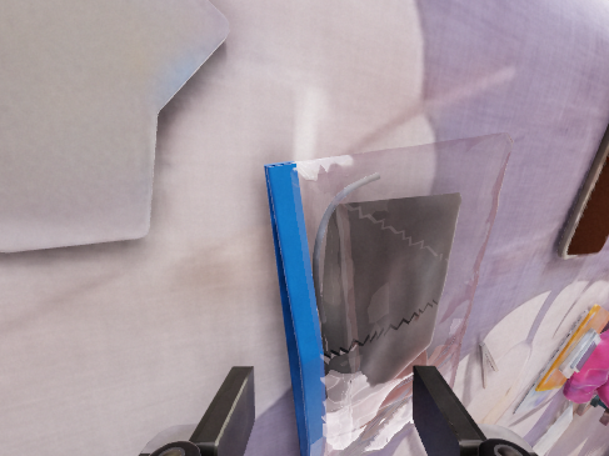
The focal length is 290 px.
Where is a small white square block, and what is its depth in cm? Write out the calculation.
Pixel: (570, 356)
Endpoints: (550, 389), (606, 310)
Size in the image = sqrt((606 - 550)^2 + (389 - 310)^2) = 97 px
Actual size ≈ 12.2 cm
Distance from the camera = focal length * actual size / size in the image = 290 * 12.2 / 97 = 36.5 cm
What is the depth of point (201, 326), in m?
0.108
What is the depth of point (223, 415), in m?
0.080
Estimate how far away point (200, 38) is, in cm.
7.2
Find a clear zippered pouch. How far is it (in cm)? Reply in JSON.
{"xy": [342, 284], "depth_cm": 10.3}
